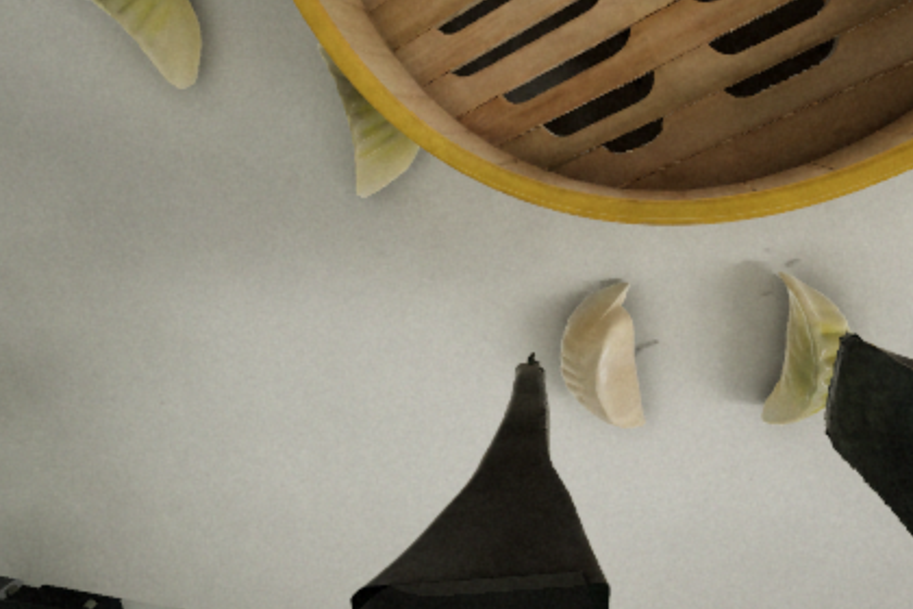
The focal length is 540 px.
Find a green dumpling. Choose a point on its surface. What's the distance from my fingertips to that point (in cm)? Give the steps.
Where the fingertips would meet: pixel (686, 387), depth ≈ 12.0 cm
Green dumpling: pixel (803, 344), depth ≈ 17.5 cm
Ahead = object depth - fingertip depth = 17.5 - 12.0 = 5.5 cm
Right of the fingertips ≈ 5.6 cm
Down from the fingertips ≈ -0.2 cm
Total distance = √(ahead² + right² + down²) = √(5.5² + 5.6² + (-0.2)²) = 7.9 cm
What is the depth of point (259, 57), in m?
0.218
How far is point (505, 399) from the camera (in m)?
0.233
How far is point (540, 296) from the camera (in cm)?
21.6
